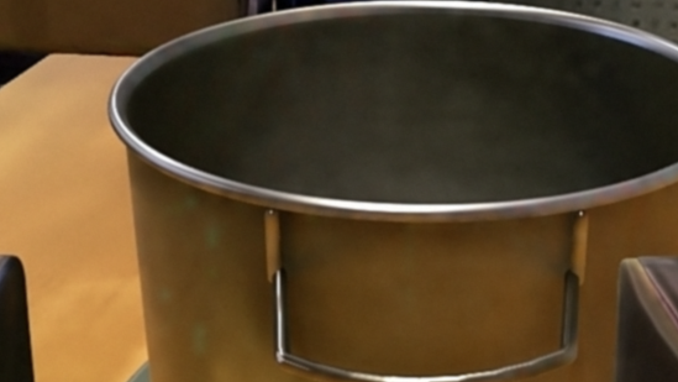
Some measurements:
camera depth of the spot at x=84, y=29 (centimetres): 147.4
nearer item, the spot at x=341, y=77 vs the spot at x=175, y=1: spot at x=341, y=77
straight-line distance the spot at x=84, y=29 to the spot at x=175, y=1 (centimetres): 13.8
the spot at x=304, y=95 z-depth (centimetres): 21.1
